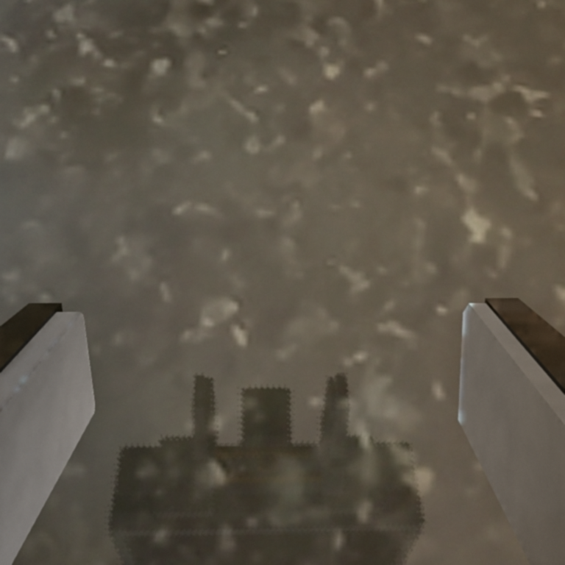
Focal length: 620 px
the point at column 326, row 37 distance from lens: 181 millimeters
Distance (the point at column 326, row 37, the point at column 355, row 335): 88 millimeters
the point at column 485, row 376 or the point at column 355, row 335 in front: the point at column 485, row 376
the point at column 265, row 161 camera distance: 173 millimeters
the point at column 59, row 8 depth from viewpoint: 182 millimeters
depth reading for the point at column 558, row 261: 169 millimeters
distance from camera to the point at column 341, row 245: 169 millimeters
